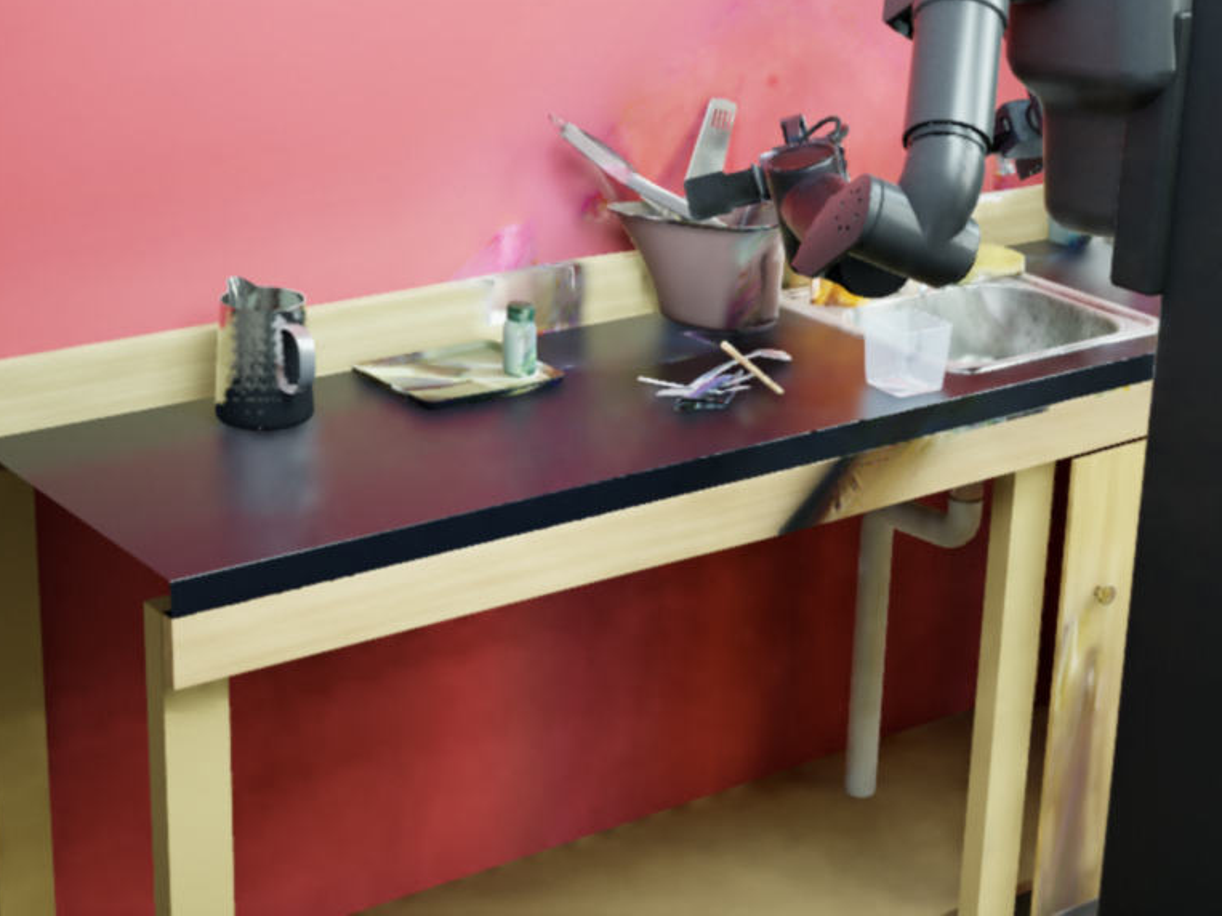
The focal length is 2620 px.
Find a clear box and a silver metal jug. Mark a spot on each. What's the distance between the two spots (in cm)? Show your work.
Clear box: at (907, 341), depth ≈ 298.2 cm
Silver metal jug: at (266, 364), depth ≈ 279.4 cm
Gap in the image plane ≈ 69.9 cm
Depth gap = 298.2 - 279.4 = 18.8 cm
Distance = √(gap in the image plane² + depth gap²) = √(69.9² + 18.8²) = 72.4 cm
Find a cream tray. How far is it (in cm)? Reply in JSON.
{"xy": [474, 381], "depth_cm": 299.5}
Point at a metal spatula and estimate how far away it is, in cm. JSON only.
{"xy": [713, 160], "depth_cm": 329.0}
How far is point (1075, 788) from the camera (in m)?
3.364
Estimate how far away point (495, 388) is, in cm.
297.6
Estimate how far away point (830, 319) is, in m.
3.277
